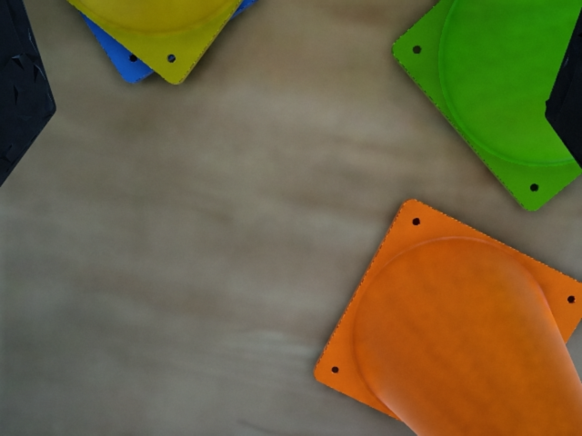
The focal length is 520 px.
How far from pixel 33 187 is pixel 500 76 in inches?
10.70

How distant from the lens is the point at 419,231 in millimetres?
310

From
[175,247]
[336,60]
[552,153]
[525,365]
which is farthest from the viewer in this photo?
[175,247]

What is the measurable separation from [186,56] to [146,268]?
130mm

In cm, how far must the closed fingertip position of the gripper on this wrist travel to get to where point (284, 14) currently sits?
23.1

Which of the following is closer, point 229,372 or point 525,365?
point 525,365

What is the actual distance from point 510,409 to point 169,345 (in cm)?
21.2

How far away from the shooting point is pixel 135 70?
0.987 feet

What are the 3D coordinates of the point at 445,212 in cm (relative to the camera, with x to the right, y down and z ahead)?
(9.2, -0.4, 31.3)

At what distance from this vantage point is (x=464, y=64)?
0.27m

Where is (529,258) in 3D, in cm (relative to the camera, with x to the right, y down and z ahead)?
(14.2, 2.4, 31.0)

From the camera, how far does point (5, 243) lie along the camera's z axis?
32.6cm

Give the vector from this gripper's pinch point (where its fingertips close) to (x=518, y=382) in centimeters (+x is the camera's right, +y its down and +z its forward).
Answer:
(8.6, 9.2, 11.5)

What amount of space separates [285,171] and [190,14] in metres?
0.10

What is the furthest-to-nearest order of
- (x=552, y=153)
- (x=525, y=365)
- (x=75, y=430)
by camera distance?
1. (x=75, y=430)
2. (x=552, y=153)
3. (x=525, y=365)

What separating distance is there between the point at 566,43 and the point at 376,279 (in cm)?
16.1

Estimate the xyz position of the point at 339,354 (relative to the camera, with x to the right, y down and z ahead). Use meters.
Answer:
(0.030, 0.085, 0.324)

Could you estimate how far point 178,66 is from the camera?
0.29 m

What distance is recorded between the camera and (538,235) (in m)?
0.31

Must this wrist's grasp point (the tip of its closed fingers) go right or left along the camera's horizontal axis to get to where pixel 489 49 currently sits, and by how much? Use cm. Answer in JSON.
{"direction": "right", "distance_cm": 9.4}

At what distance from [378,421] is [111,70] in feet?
0.90

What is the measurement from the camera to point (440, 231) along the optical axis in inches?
12.17

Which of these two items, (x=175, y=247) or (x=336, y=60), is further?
(x=175, y=247)

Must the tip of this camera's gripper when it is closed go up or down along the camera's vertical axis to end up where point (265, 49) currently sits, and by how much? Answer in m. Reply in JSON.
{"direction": "up", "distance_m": 0.069}

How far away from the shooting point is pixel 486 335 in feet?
0.75

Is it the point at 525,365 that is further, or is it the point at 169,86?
the point at 169,86

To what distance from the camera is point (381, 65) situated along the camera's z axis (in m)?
0.30
